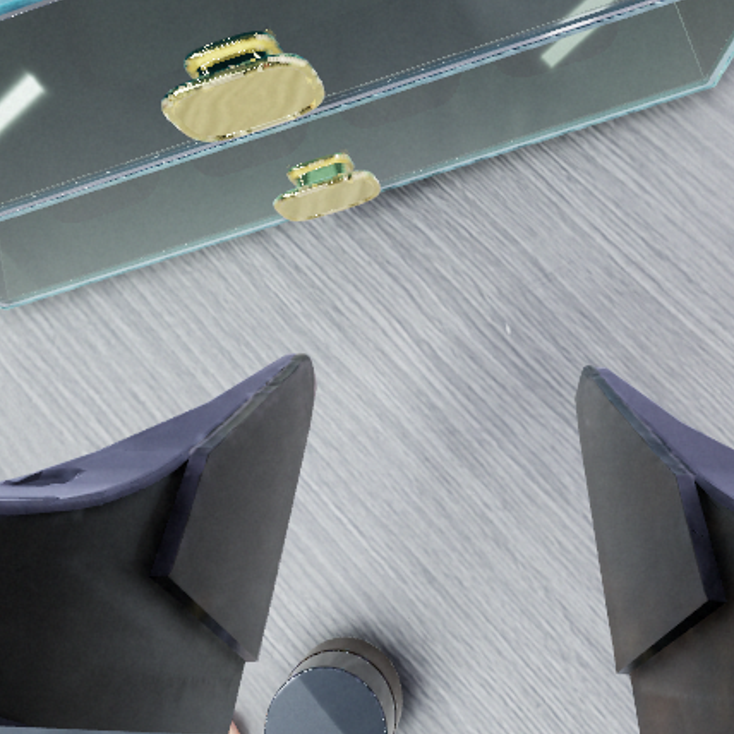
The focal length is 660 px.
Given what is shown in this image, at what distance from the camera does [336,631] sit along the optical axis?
28.0cm

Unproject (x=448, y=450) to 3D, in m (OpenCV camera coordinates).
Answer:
(0.037, 0.033, 0.274)

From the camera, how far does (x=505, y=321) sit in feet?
0.89

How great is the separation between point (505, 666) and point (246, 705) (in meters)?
0.11

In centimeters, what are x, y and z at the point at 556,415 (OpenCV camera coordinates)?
(8.1, 1.8, 26.5)

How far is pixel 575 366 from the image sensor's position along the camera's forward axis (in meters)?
0.26

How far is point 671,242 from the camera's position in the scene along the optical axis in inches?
10.16

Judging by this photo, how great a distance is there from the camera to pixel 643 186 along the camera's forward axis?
0.859 ft

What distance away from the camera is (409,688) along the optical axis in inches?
10.71

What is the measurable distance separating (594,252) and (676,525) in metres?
0.20

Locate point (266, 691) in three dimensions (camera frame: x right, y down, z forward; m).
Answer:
(-0.037, 0.130, 0.285)

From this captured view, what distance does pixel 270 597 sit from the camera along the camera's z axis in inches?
5.15

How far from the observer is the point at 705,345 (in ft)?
0.83

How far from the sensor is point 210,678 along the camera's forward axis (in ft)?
0.35
